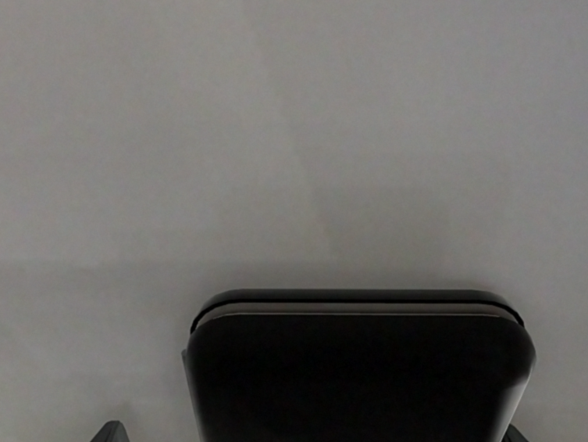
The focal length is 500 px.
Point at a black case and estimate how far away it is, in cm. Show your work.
Pixel: (292, 439)
Opposite edges: (196, 426), (514, 412)
Size in the image = √((514 − 196)² + (426 − 412)²) = 318 px
Physical size ≈ 6.1 cm
Distance = focal length × physical size / size in the image = 500 × 6.1 / 318 = 9.6 cm
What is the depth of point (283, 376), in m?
0.088
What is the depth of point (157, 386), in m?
0.123
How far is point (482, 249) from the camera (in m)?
0.095
